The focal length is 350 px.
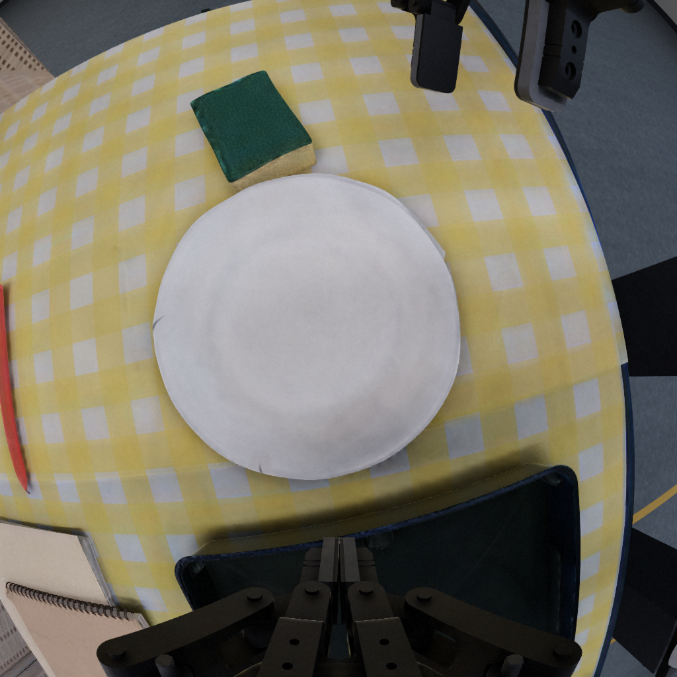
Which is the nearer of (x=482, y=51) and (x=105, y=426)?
(x=105, y=426)

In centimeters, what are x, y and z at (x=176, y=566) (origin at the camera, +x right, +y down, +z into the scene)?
(-10.9, 15.4, 17.9)

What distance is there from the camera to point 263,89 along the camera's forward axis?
0.717 ft

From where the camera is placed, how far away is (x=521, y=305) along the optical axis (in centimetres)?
22.9

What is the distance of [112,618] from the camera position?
18.6 centimetres

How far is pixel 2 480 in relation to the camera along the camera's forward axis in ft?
0.706

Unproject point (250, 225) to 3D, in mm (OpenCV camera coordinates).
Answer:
(-61, -78, 224)

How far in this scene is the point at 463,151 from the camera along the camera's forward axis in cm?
24.0

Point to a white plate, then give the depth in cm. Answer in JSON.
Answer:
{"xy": [346, 293], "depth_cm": 22.4}

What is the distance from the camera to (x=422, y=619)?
0.077m

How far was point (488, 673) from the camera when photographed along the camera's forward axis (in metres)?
0.053

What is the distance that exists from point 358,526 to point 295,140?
0.260 metres

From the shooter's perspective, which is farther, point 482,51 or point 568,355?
point 482,51

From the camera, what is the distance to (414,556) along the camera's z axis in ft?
0.686

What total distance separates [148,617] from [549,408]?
38.7 centimetres

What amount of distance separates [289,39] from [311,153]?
0.563ft

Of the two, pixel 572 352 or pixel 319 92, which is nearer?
pixel 572 352

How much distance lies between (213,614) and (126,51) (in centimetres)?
51.4
